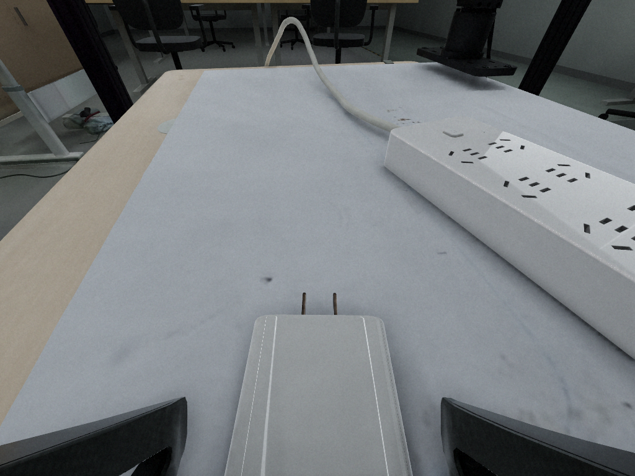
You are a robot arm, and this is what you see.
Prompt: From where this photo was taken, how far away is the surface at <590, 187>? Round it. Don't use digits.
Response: Fourteen centimetres

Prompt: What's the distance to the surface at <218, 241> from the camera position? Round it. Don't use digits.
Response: Fifteen centimetres

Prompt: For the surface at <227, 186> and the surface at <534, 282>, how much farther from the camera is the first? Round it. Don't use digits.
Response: Six centimetres

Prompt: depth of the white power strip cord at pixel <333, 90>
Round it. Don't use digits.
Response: Thirty-five centimetres

